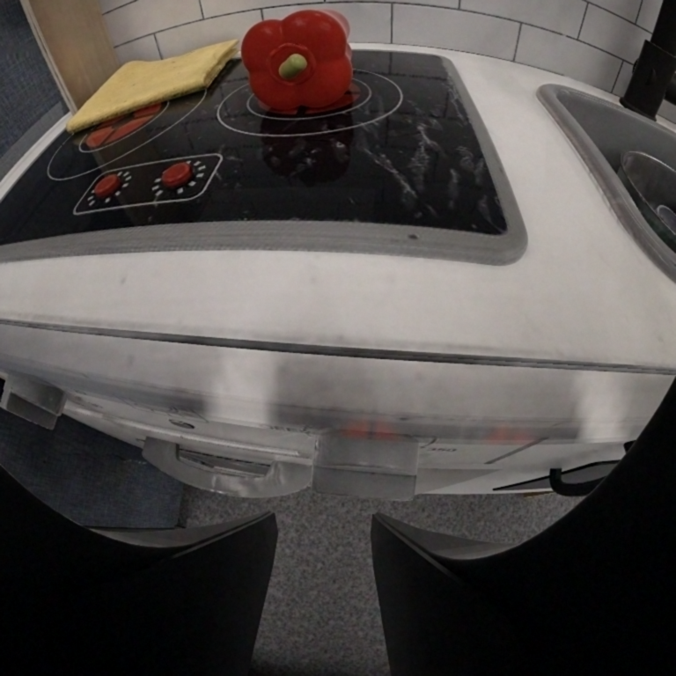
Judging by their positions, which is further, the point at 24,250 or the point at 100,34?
the point at 100,34

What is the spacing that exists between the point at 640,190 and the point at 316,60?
260mm

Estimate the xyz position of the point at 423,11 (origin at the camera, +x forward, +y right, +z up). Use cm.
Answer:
(17.1, 6.3, 24.1)

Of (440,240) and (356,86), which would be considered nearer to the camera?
(440,240)

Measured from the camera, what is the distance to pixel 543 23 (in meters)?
0.154

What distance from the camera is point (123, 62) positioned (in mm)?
207

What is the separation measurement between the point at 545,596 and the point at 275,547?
10.0 centimetres

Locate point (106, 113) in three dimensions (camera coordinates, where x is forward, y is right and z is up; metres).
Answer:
(0.151, -0.143, 0.139)

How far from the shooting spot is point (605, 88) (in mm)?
182

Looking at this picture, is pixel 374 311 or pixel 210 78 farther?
pixel 210 78

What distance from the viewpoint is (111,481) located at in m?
0.420

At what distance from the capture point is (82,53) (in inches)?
6.31

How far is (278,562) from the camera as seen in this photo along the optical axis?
57.9 centimetres

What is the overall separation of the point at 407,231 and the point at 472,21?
0.776 ft

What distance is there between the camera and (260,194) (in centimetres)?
10.2

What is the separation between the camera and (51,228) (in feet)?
0.354

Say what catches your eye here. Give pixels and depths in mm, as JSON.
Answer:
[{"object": "yellow cloth", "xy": [135, 81], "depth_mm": 173}, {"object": "red capsicum", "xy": [306, 68], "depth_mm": 110}]

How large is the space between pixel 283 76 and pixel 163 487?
26.76 inches
